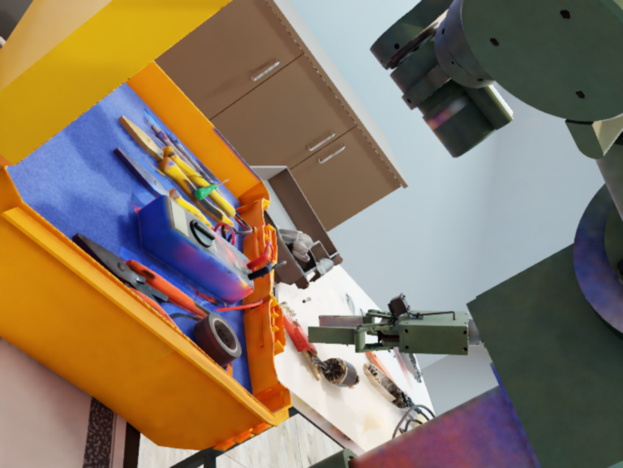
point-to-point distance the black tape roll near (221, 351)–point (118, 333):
4.7 inches.
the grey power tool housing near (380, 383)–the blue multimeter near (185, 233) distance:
25.9 inches.
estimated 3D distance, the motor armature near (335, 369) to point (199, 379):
16.8 inches.
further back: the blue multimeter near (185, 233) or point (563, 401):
The blue multimeter near (185, 233).
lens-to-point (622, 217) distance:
15.9 inches.
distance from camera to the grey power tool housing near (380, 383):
47.4 inches.
